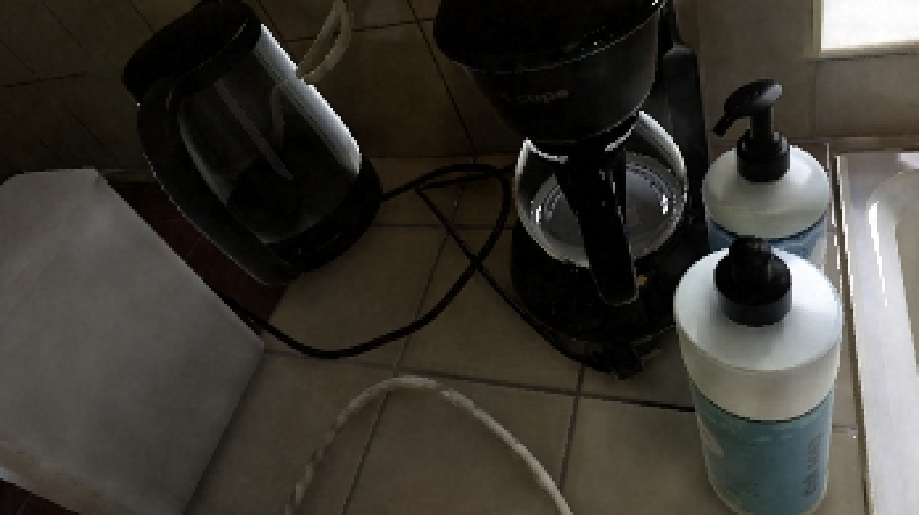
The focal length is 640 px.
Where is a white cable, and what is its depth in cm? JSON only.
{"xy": [532, 460], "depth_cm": 37.7}
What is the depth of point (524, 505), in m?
0.411
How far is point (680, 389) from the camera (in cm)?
42.5
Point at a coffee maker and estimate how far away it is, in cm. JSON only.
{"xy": [587, 223], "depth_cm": 36.3}
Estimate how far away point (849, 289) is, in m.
0.431
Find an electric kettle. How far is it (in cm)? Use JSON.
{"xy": [334, 225], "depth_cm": 61.6}
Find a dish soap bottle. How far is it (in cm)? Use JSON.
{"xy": [785, 426], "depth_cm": 27.0}
